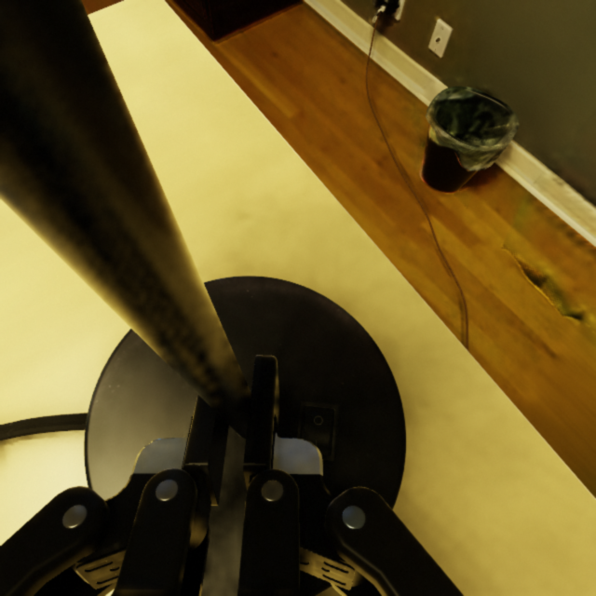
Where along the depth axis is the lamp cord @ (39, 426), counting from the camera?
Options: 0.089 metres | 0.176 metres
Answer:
0.176 metres
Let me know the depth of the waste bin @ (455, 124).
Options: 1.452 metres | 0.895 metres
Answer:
1.452 metres
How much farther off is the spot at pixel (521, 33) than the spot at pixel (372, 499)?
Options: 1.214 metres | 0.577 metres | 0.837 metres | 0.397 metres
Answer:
1.214 metres
